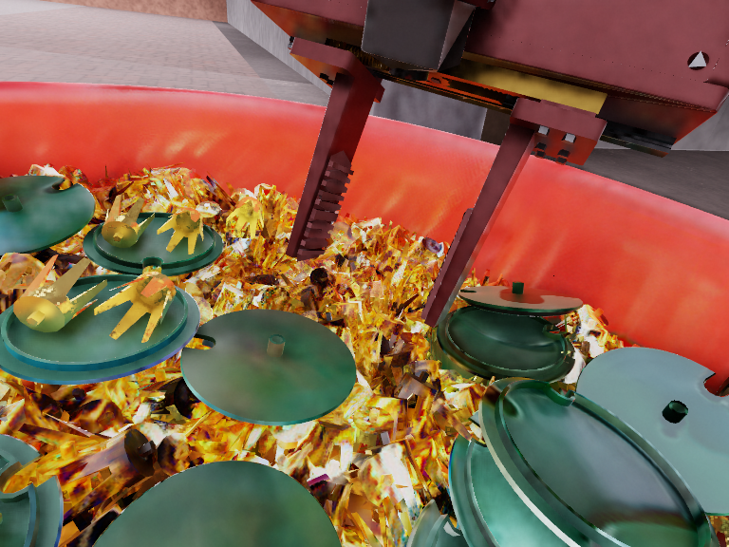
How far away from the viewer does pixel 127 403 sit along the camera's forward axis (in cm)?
18.6

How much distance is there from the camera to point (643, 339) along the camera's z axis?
247mm

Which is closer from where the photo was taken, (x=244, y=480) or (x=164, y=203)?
(x=244, y=480)

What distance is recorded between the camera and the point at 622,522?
0.114 metres

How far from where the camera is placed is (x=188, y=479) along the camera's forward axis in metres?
0.130

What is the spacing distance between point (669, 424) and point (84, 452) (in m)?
0.234

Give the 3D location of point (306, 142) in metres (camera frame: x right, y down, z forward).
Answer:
(-0.052, -0.115, 0.354)

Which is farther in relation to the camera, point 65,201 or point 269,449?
point 65,201

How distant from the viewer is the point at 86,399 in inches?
6.72

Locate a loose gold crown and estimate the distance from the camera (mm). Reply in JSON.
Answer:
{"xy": [247, 207], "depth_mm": 303}

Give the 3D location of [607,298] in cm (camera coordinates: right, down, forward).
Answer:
(16.2, 1.7, 26.7)

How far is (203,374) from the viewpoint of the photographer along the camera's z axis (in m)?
0.160

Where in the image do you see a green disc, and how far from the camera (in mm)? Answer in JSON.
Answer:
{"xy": [262, 358], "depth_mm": 176}

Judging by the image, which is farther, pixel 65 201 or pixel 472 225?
pixel 65 201

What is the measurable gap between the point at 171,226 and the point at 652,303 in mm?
301

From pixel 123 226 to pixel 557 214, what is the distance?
0.284 meters

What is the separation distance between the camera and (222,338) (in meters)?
0.183

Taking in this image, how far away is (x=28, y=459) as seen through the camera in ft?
0.408

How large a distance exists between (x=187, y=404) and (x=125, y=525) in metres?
0.049
